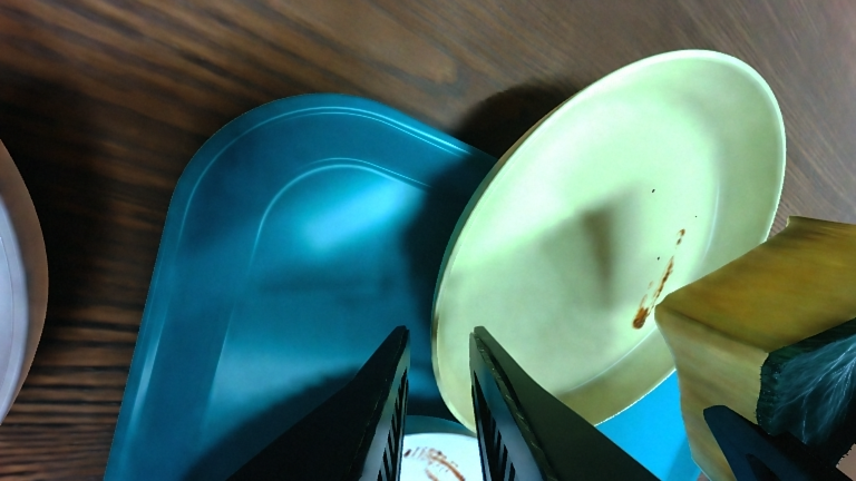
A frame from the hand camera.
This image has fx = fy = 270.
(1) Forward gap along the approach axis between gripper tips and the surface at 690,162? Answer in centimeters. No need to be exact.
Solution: ~6 centimeters
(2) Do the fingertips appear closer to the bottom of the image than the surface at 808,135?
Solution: yes
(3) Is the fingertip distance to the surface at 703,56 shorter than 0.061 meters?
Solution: no
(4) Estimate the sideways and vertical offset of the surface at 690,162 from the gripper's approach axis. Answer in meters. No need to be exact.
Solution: right 0.12 meters and up 0.05 meters
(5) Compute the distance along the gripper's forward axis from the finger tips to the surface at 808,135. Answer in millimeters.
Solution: ~175 millimeters
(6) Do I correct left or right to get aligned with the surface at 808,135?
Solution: right
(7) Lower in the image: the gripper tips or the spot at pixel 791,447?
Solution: the spot at pixel 791,447
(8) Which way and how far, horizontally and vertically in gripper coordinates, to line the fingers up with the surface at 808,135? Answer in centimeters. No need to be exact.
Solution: right 32 centimeters and up 6 centimeters
